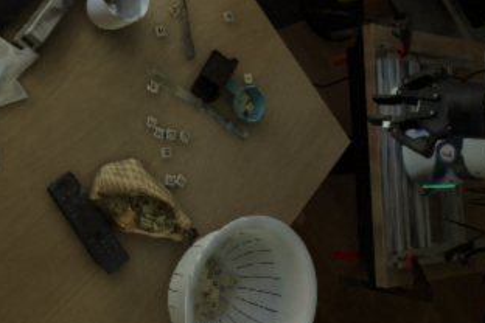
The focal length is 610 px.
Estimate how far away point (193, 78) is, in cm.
117.0
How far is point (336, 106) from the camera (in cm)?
246.4
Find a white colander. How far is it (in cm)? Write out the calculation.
Position in the image: (303, 289)
Edges: (169, 287), (317, 287)
Size in the image = 317 - 169 = 148 px
Actual size: about 25.9 cm
Distance from the camera = focal length * actual size / size in the image = 610 * 25.9 / 148 = 106.8 cm
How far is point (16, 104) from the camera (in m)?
0.98
